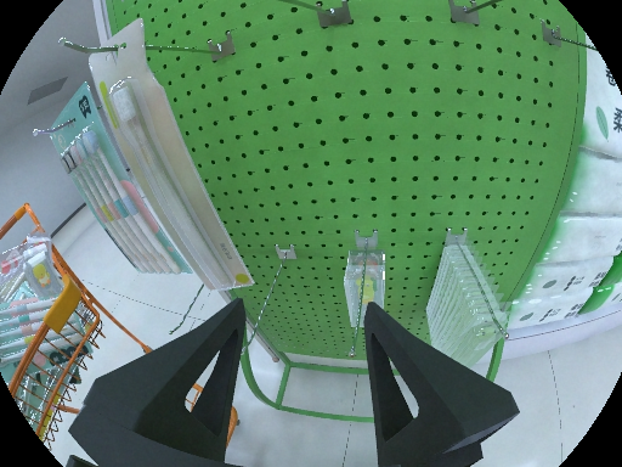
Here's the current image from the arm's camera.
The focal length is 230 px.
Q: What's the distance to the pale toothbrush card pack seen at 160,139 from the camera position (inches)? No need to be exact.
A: Approx. 5 inches.
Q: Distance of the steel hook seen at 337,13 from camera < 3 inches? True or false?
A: False.
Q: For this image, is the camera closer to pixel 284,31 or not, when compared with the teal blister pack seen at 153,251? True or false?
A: True.
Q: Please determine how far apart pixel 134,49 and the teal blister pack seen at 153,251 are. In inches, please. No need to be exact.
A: Approx. 8 inches.
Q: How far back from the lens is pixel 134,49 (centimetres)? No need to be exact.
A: Approx. 9 centimetres.
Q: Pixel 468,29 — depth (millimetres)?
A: Approx. 124 millimetres.
